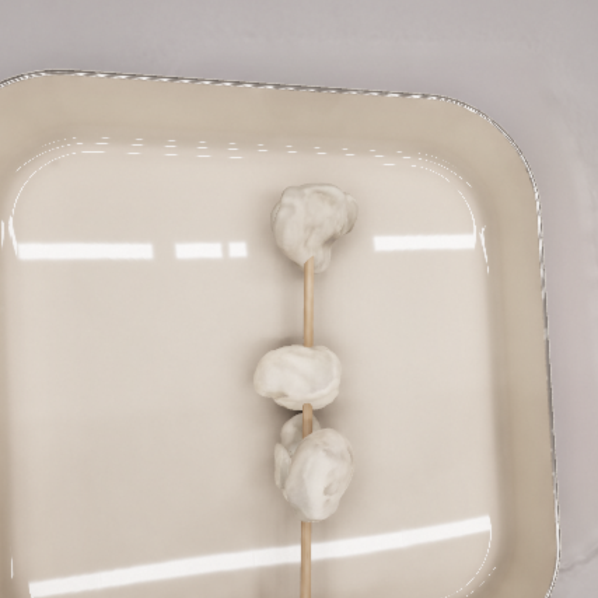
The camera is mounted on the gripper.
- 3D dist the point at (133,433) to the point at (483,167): 12cm
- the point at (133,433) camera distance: 13cm
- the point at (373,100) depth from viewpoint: 14cm
